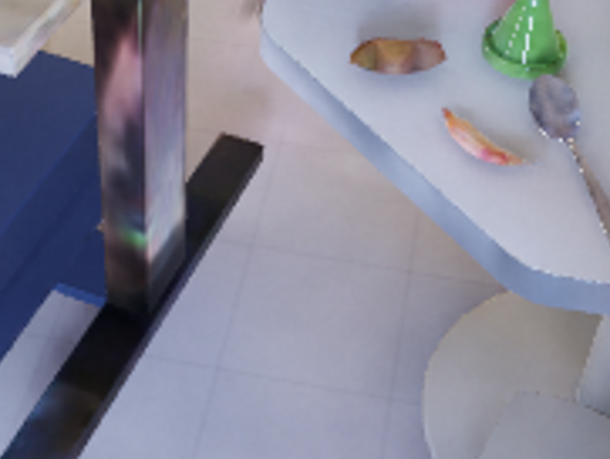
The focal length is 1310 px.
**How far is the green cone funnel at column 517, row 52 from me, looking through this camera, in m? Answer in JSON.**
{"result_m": 1.03}

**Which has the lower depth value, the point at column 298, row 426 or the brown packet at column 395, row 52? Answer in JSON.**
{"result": "brown packet at column 395, row 52"}

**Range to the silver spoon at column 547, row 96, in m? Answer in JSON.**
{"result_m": 1.00}

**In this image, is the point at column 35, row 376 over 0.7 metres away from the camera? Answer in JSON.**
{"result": true}

